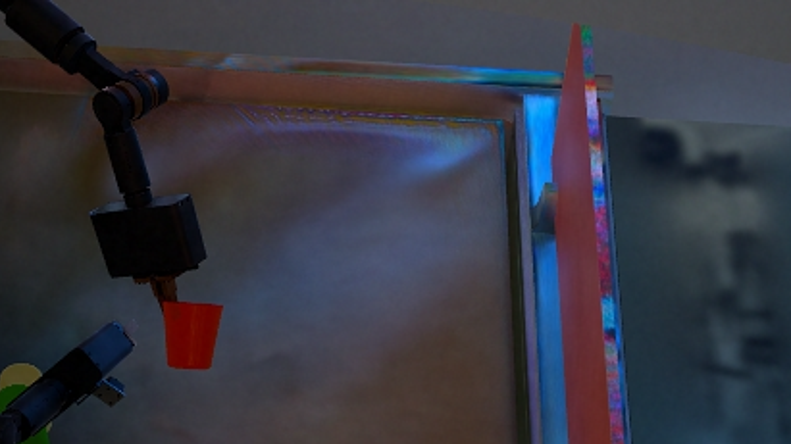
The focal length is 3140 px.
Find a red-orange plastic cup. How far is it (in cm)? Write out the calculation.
Position in the image: (193, 343)
Edge pixels: (193, 303), (193, 368)
Apparent span = 368 - 303 = 65 px
True span: about 8.4 cm
Depth = focal length * true span / apparent span = 3140 * 8.4 / 65 = 405.8 cm
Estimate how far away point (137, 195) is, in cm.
403.3
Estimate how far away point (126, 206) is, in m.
4.059
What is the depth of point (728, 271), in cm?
442.0
